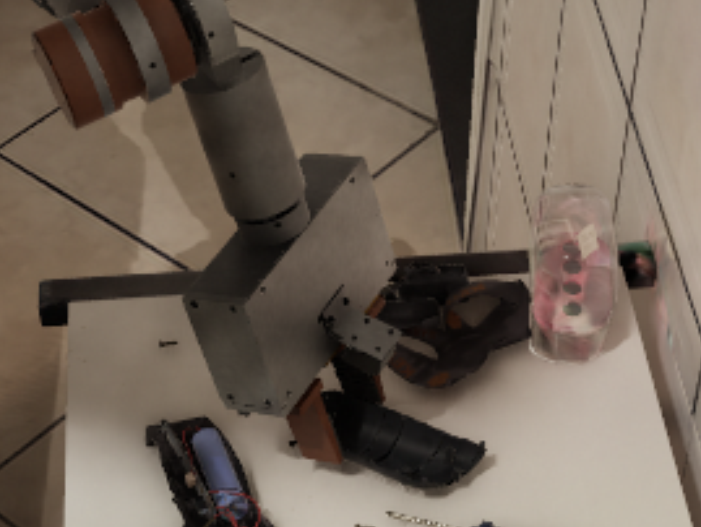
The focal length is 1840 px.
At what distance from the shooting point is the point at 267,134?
3.309 ft

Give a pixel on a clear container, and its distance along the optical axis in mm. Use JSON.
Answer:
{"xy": [556, 345], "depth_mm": 1204}

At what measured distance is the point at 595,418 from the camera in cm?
118.6

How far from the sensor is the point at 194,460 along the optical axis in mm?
1142

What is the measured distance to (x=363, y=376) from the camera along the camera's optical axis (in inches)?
45.15

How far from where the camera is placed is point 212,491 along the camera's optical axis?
1103mm

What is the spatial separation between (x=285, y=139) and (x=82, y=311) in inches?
11.73

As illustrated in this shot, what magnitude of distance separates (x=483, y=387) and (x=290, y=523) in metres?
0.17

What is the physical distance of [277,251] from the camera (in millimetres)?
1039

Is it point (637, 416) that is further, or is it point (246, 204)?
point (637, 416)

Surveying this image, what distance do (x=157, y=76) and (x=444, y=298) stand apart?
1.174 feet

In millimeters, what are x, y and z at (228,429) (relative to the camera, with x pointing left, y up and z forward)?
(79, -106, 1179)

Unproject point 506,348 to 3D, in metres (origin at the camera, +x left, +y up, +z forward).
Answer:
(-0.104, -0.057, 1.233)

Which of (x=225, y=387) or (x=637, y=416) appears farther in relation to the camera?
(x=637, y=416)

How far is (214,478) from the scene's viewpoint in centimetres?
111.2

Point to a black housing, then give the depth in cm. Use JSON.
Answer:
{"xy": [379, 426], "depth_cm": 115.8}

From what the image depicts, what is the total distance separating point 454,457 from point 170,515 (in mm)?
180

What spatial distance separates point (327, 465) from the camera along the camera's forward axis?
45.49 inches

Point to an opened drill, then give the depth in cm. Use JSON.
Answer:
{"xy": [209, 517], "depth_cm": 111.8}
